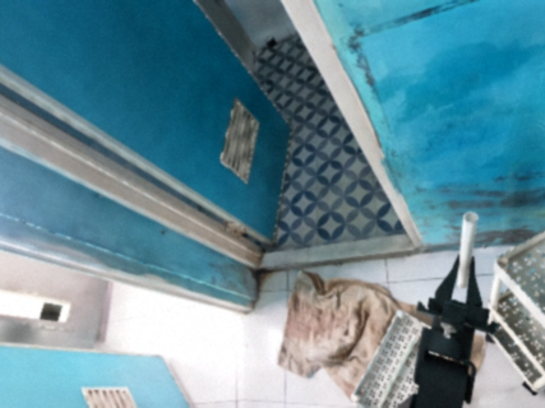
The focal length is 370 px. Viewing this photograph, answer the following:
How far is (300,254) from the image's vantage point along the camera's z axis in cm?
144.2

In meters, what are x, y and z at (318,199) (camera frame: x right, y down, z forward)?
(0.198, -0.019, 1.554)

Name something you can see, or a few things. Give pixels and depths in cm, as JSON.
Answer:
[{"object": "white perforated shelf", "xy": [398, 316], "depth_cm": 118.8}]

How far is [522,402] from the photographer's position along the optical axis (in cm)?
98.6

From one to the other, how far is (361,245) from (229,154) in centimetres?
58.5

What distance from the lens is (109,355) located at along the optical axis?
4.525ft

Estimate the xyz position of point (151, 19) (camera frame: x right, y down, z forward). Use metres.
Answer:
(-0.334, -0.510, 1.025)

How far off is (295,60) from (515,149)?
1.488 metres

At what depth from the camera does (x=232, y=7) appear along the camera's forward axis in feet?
6.362

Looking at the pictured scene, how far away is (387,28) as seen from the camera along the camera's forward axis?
457 millimetres

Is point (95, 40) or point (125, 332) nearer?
point (95, 40)

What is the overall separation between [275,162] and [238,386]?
0.915m

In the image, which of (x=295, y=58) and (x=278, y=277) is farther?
(x=295, y=58)

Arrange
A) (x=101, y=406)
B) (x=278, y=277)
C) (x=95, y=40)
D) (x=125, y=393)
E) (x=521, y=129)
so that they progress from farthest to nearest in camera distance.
(x=278, y=277) → (x=125, y=393) → (x=101, y=406) → (x=95, y=40) → (x=521, y=129)

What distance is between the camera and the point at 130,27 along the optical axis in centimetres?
96.4

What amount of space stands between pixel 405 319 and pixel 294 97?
1189mm

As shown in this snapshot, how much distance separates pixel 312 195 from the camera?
5.174ft

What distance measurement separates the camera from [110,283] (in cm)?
197.3
